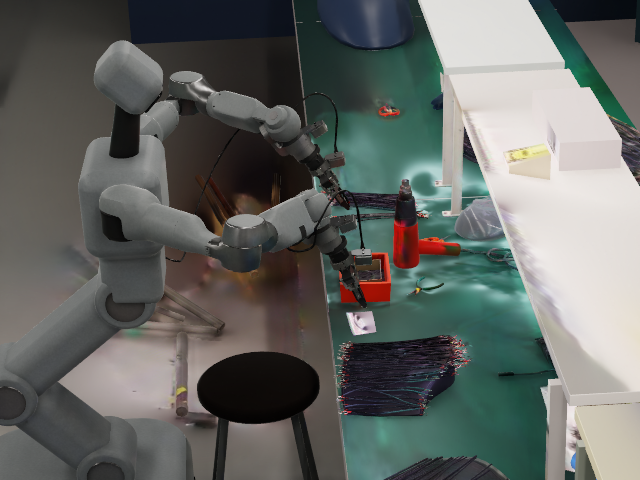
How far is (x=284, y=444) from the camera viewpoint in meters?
4.731

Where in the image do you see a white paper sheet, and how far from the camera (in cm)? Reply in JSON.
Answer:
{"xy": [357, 327], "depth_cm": 384.1}

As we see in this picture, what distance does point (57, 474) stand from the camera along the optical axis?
4136 millimetres

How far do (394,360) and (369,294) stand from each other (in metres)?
0.412

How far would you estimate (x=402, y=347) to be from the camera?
3.618 metres

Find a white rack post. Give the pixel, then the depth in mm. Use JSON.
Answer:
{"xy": [457, 140], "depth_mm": 4339}

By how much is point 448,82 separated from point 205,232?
1.291 metres

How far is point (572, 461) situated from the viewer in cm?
321.4

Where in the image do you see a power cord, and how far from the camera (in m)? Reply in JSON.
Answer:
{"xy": [505, 259], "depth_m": 4.121}

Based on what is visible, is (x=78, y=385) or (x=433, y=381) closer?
(x=433, y=381)

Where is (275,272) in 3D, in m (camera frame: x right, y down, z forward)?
(-0.169, 0.123, 5.804)

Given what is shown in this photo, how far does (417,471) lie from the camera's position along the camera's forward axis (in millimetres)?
3232

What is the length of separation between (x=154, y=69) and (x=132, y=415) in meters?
1.595

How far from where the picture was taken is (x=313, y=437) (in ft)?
15.620

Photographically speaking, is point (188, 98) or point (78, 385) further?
point (78, 385)

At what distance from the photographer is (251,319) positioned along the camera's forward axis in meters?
5.472

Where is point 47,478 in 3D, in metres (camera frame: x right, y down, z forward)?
(-0.734, 0.642, 4.121)

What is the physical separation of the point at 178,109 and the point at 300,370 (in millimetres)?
796

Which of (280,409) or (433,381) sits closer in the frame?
(433,381)

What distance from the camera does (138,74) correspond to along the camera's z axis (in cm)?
361.8

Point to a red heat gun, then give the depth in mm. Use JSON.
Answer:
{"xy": [405, 205], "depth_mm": 4059}
